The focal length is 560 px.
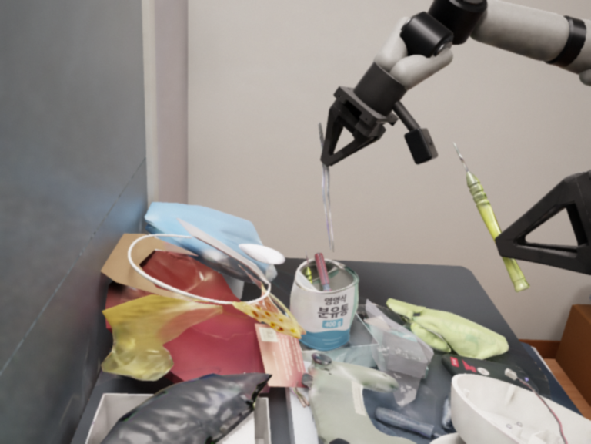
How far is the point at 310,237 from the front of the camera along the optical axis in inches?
76.00

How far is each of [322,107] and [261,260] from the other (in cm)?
105.9

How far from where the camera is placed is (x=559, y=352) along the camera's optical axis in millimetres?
2130

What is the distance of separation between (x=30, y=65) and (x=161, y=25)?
2.493ft

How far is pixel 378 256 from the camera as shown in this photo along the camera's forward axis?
6.466 feet

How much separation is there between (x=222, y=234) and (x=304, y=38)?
0.92 metres

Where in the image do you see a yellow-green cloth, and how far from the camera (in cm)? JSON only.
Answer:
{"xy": [462, 341], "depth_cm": 88.2}

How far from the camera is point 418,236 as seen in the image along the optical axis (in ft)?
6.39

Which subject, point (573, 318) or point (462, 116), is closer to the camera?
point (462, 116)

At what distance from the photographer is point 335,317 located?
79.5 centimetres

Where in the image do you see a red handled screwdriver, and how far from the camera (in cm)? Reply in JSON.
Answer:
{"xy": [317, 257], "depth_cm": 84.7}

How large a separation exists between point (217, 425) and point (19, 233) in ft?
0.95

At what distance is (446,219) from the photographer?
1926 mm

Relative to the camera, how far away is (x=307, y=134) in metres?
1.78

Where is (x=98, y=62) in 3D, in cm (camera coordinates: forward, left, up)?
(72.1, 25.3, 20.3)

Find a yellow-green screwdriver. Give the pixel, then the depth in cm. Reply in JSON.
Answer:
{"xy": [489, 213], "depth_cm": 42.8}

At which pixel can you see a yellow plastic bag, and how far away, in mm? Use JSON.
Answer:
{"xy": [147, 329], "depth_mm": 710}

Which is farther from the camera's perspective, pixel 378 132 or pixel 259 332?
pixel 259 332

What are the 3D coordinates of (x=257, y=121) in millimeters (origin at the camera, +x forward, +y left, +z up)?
(1761, 119, 314)

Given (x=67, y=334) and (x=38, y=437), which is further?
(x=67, y=334)

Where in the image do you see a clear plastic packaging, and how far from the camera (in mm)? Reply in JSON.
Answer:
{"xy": [399, 347], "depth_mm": 801}

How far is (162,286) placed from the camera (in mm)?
695
